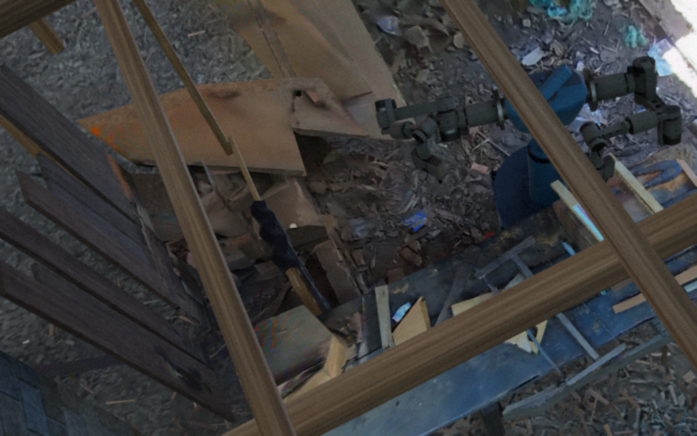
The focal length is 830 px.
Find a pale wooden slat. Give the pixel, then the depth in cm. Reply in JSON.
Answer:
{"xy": [561, 192], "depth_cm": 342.6}

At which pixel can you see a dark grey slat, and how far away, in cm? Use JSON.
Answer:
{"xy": [461, 277], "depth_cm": 353.3}

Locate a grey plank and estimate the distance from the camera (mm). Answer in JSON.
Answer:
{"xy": [381, 301], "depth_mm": 3510}

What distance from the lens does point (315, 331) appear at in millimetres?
3353

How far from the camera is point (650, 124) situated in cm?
301.4

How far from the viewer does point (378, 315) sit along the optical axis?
11.407ft

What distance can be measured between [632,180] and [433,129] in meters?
0.904

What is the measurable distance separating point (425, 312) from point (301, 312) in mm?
523

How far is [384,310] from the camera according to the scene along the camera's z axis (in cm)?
348.4

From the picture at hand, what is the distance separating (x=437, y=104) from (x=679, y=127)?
90.7 cm

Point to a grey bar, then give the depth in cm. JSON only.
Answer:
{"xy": [564, 320], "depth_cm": 330.4}

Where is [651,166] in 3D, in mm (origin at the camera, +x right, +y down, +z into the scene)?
(1303, -221, 3573)

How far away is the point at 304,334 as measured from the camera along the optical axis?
3358mm

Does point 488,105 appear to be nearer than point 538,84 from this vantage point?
No

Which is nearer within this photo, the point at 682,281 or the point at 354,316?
the point at 682,281

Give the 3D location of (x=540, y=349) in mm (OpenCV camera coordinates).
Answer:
(756, 516, 3266)

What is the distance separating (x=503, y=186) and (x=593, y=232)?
2.742ft

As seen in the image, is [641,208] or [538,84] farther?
[641,208]

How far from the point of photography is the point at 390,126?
3272mm

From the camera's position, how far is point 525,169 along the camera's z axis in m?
4.106

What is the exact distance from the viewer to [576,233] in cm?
340.4
